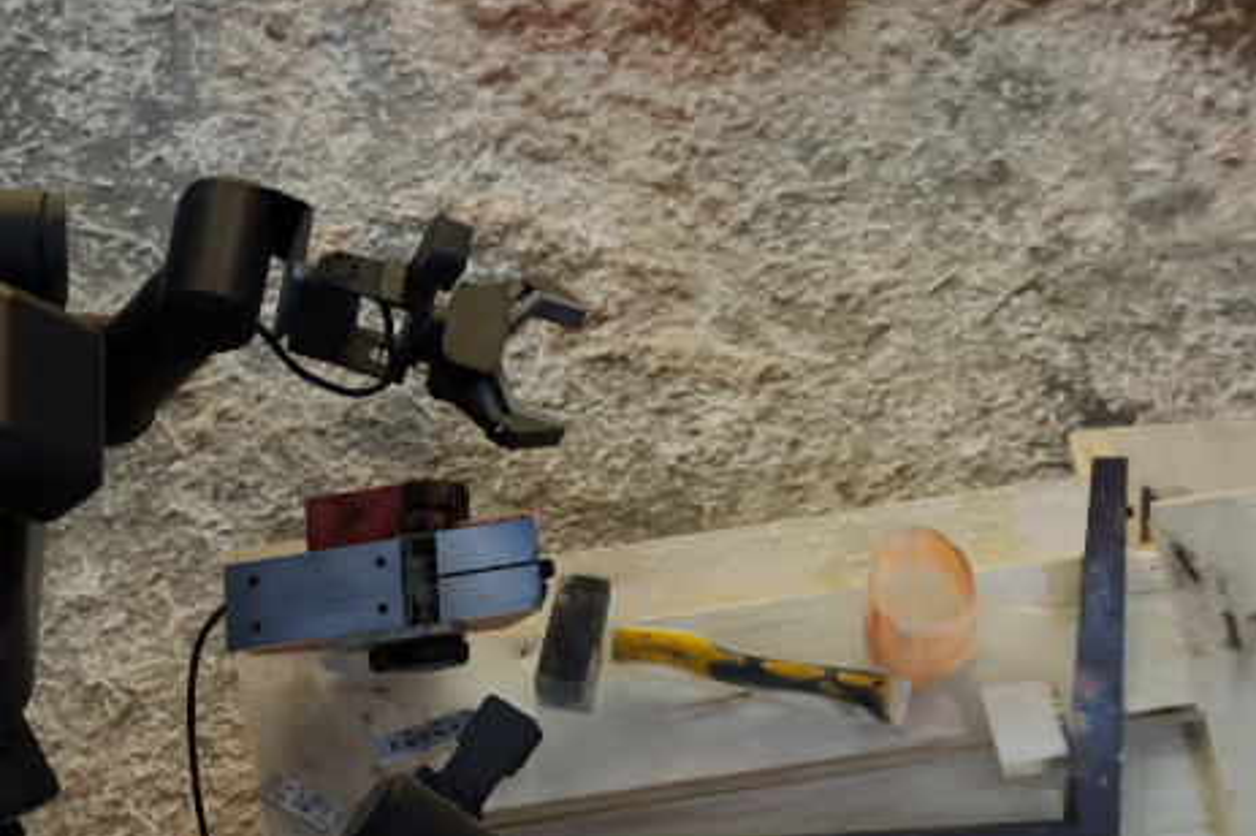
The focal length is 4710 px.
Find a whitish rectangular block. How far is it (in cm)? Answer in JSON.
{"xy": [1043, 728], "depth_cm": 370.4}
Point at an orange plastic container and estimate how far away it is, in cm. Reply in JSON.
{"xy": [920, 595], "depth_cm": 378.0}
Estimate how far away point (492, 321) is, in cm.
361.5
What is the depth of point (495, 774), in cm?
343.2
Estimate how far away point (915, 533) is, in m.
3.714
